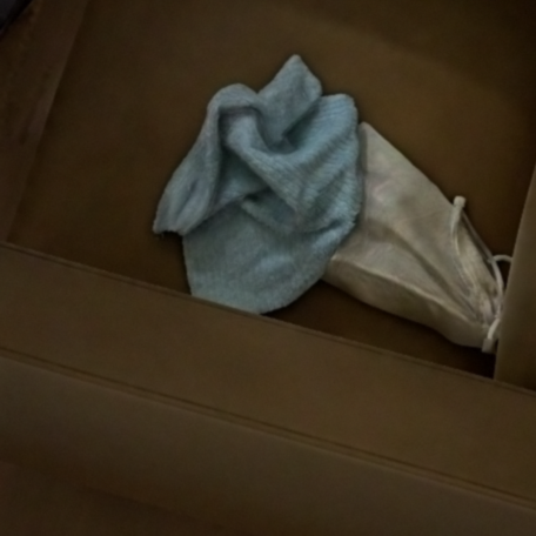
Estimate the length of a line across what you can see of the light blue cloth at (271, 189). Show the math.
Real span ≈ 18.1 cm
Edges: (191, 148), (352, 230)
Apparent span = √((352 - 191)² + (230 - 148)²) = 181 px
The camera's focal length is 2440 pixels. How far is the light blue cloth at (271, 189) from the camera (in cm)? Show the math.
Distance from the camera = focal length · real span / apparent span = 2440 · 18.1 / 181 = 244.0 cm
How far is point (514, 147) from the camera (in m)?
2.501
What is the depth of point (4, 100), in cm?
298.1
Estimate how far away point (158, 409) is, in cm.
221.0
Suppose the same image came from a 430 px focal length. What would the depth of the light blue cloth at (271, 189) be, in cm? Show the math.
Distance from the camera = focal length · real span / apparent span = 430 · 18.1 / 181 = 43.0 cm
